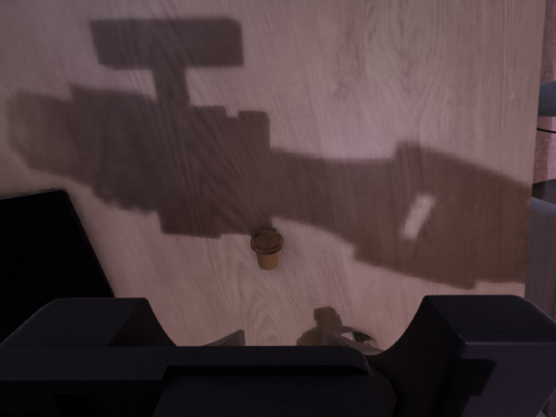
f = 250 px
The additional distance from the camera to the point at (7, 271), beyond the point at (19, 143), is 36 millimetres.
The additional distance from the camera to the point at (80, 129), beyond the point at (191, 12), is 32 millimetres.
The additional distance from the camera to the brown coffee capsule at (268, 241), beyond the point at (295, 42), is 39 millimetres.
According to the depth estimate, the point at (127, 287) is 278 millimetres from the camera.
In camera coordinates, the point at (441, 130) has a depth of 211 millimetres.
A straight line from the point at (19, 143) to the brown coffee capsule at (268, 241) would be 239 millimetres long.
